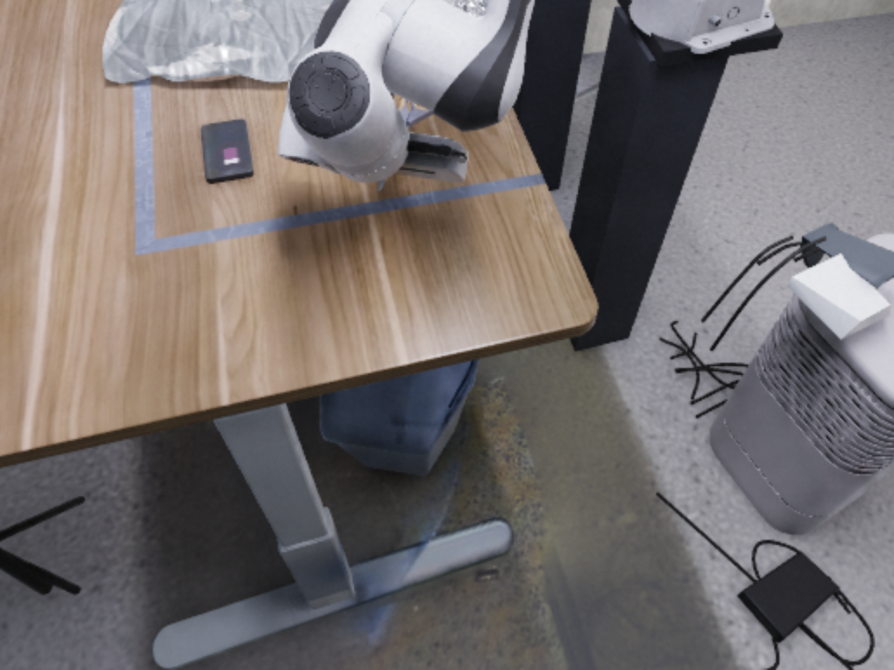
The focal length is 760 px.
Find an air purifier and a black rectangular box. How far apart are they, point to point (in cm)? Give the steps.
Air purifier: at (884, 389), depth ≈ 115.8 cm
Black rectangular box: at (766, 597), depth ≈ 146.8 cm
Offset across the image ≈ 47.0 cm
Depth offset = 146.8 − 115.8 = 31.0 cm
Straight-line distance = √(offset across the image² + depth offset²) = √(47.0² + 31.0²) = 56.3 cm
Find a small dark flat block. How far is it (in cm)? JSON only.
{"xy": [224, 141], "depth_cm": 95.7}
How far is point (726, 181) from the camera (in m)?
2.21
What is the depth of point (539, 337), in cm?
83.6
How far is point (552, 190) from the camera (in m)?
2.13
